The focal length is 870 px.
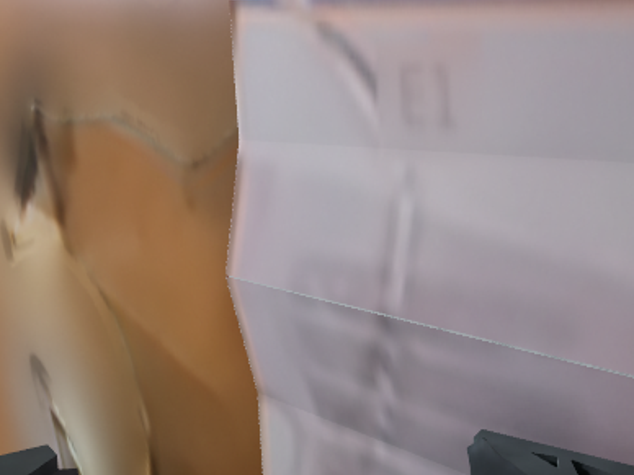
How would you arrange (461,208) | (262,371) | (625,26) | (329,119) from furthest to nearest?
(262,371)
(329,119)
(461,208)
(625,26)

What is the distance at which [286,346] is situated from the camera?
0.17 metres

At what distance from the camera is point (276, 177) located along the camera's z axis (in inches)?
6.42

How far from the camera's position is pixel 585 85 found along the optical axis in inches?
4.58

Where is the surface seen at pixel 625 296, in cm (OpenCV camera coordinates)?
(4.0, 0.8, 11.3)

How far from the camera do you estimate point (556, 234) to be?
121 millimetres

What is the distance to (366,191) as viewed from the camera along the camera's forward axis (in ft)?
0.48

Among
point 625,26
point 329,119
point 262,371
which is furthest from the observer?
point 262,371

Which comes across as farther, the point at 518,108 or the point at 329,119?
the point at 329,119

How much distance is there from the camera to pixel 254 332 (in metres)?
0.17

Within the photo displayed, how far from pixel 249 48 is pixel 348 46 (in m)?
0.03

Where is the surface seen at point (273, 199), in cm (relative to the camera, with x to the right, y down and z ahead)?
(-0.8, -0.7, 16.3)

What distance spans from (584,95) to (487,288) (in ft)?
0.10

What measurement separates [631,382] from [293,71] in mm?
79

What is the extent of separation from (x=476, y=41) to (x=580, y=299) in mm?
40

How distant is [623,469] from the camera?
104 millimetres

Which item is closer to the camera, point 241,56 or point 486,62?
point 486,62

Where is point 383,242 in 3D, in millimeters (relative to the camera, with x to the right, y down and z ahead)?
(11, 1, 143)

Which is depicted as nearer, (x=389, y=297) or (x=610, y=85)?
(x=610, y=85)

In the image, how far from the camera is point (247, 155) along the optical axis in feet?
0.56

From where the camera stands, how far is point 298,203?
158mm
